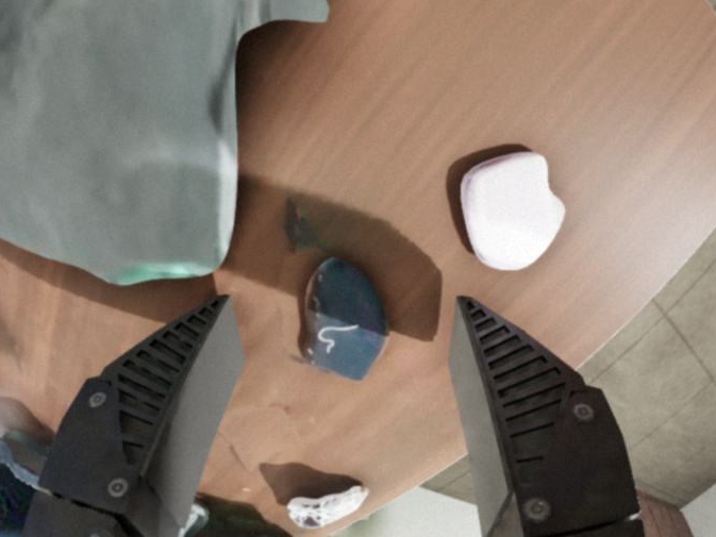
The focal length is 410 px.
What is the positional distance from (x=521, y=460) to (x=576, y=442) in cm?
1.3

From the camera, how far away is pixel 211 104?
0.298ft

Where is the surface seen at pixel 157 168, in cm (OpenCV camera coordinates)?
(-5.6, -2.7, 10.2)

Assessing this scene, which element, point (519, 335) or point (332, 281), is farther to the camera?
point (332, 281)

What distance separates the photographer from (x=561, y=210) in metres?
0.105

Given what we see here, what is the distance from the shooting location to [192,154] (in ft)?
0.331

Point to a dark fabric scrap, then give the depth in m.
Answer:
[347,292], 0.123 m

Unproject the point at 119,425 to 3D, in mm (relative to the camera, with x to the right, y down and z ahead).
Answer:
(-53, 35, 75)

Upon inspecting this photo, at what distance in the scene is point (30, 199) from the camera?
3.81 inches

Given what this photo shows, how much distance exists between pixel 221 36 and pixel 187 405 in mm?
85

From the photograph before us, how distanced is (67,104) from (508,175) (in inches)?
4.83

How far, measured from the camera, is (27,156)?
0.089 metres

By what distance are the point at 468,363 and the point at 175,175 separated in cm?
9.4

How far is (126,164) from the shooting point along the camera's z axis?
99mm

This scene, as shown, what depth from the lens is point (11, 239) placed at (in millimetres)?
102

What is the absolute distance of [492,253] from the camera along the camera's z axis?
0.370 feet

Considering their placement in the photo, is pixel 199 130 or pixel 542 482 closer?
pixel 542 482
